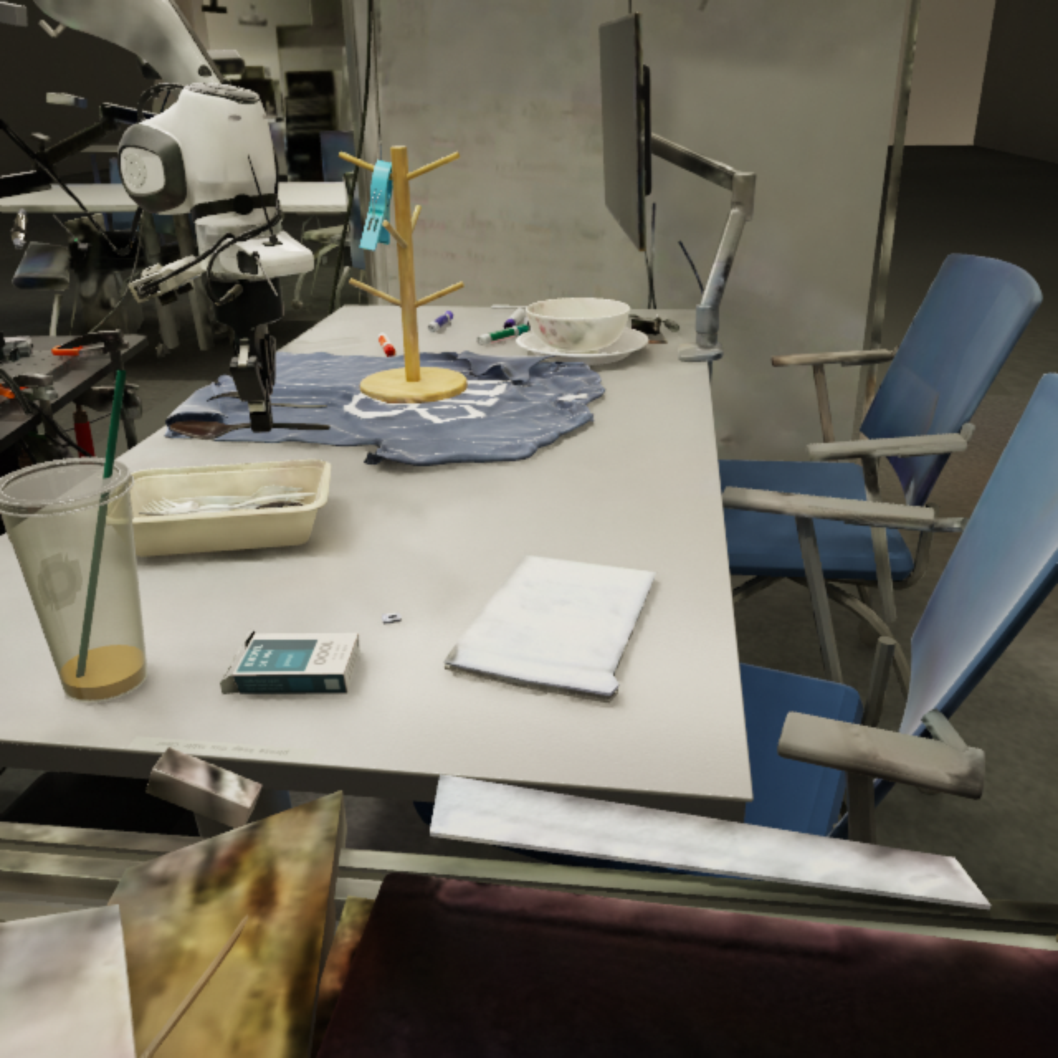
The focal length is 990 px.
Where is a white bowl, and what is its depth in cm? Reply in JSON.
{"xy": [566, 336], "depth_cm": 162.9}
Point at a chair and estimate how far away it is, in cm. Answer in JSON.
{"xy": [822, 739], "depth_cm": 79.9}
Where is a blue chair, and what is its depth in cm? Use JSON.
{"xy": [969, 300], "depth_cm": 173.4}
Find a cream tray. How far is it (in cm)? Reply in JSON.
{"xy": [146, 490], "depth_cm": 108.1}
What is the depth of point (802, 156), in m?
2.40
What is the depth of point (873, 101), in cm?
232.9
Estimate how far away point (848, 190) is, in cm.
241.6
